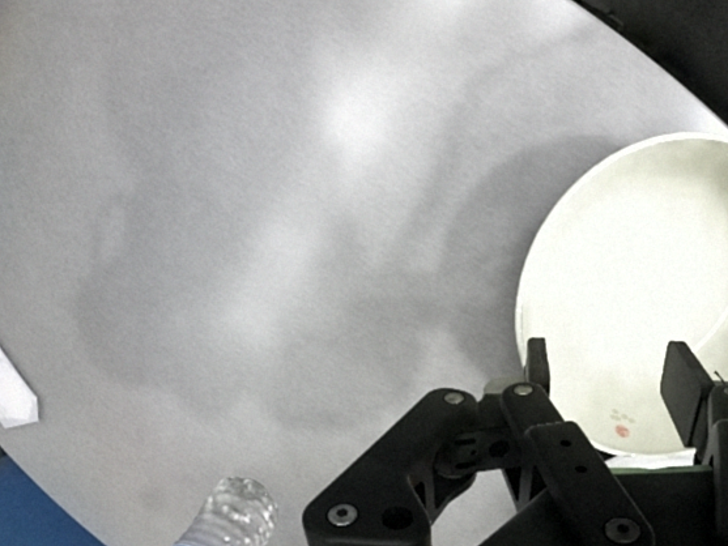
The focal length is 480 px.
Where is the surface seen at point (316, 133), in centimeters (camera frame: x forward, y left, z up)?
(29.5, 3.2, 8.6)

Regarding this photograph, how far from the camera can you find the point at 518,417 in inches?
4.17

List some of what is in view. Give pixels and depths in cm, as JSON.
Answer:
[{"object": "white napkin", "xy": [3, 383], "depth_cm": 47.3}, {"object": "clear plastic water bottle", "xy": [231, 529], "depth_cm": 33.2}]

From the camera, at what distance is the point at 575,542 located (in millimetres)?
69

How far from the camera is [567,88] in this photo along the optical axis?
0.25 meters

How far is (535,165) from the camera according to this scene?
264mm

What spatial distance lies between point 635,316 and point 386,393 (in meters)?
0.18

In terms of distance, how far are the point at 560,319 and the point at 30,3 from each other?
525 millimetres

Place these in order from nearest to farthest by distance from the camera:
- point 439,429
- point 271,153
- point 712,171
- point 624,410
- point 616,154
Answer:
point 439,429 → point 616,154 → point 712,171 → point 624,410 → point 271,153

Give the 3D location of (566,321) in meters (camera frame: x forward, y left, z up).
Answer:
(0.263, -0.118, -0.029)

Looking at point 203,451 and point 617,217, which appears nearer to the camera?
point 617,217

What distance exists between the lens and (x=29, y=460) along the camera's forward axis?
1.697ft

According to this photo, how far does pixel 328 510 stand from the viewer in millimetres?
83

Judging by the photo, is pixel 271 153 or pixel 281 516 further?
pixel 281 516

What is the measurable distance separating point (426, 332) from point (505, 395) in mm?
195

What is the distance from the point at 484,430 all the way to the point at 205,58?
301mm

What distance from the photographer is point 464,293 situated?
297 mm

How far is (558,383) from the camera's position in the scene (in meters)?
0.24
